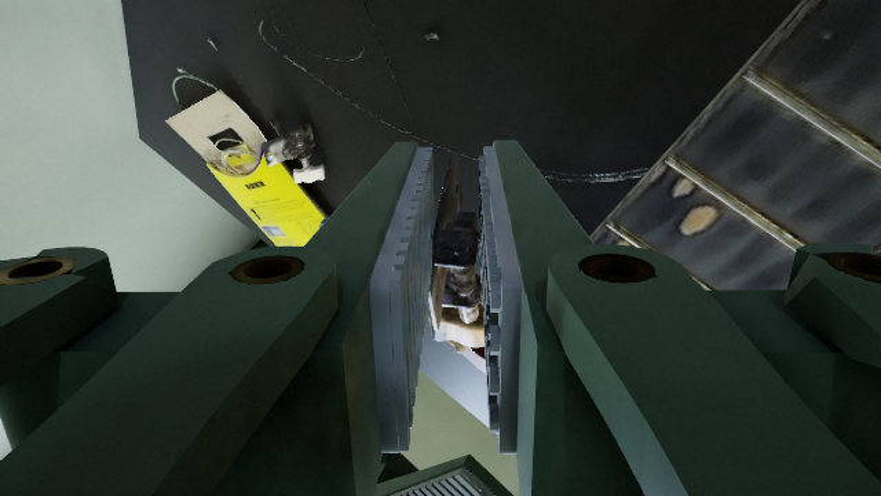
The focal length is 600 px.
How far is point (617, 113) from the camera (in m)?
0.267
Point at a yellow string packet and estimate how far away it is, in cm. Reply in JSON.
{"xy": [285, 204], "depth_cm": 47.8}
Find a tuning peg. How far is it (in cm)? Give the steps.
Pixel: (287, 146)
Edges: (265, 158), (315, 142)
Size in the image = √((315 − 265)² + (158 − 142)²) = 52 px
Physical size ≈ 3.5 cm
Depth = focal length × physical size ÷ size in the image = 600 × 3.5 ÷ 52 = 40.4 cm
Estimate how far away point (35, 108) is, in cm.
43.9
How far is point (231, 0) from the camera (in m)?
0.361
